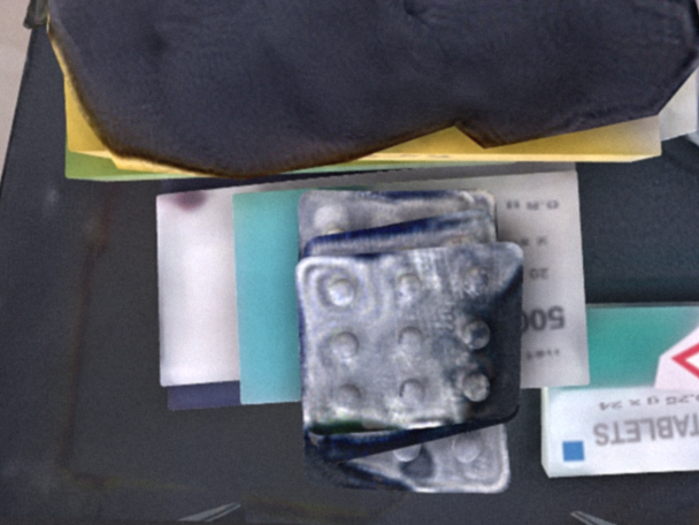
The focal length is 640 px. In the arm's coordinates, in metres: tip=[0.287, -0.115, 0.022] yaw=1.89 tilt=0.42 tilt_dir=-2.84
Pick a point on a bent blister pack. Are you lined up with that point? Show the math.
Bent blister pack: at (383, 344)
Spot straight below the gripper: (404, 449)
Gap right in the image ~ -0.007 m
Gap up in the image ~ 0.033 m
Image right, in the arm's axes = (cos(yaw), sin(yaw)) = (cos(1.89), sin(1.89)) = (-0.314, 0.949)
Image up, in the arm's axes = (-sin(yaw), cos(yaw)) = (-0.949, -0.314)
Move = gap right * image right + gap up * image up = -0.007 * (-0.314, 0.949) + 0.033 * (-0.949, -0.314) = (-0.029, -0.017) m
Target = tip + move = (0.287, -0.115) + (-0.029, -0.017) = (0.258, -0.132) m
Length of the move = sqrt((-0.029)**2 + (-0.017)**2) = 0.034 m
Lined up (within 0.02 m)? 0.034 >= 0.02, so no
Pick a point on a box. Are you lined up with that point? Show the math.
Box: at (650, 418)
Spot straight below the gripper: (404, 449)
Gap right in the image ~ 0.107 m
Gap up in the image ~ -0.017 m, after correcting for the viewing angle (in raw pixels, the point is above the landing spot)
Image right, in the arm's axes = (cos(yaw), sin(yaw)) = (cos(1.89), sin(1.89)) = (-0.314, 0.949)
Image up, in the arm's axes = (-sin(yaw), cos(yaw)) = (-0.949, -0.314)
Move = gap right * image right + gap up * image up = 0.107 * (-0.314, 0.949) + (-0.017) * (-0.949, -0.314) = (-0.017, 0.107) m
Target = tip + move = (0.287, -0.115) + (-0.017, 0.107) = (0.270, -0.008) m
Length of the move = sqrt((-0.017)**2 + 0.107**2) = 0.108 m
Lined up (within 0.02 m)? 0.108 >= 0.02, so no
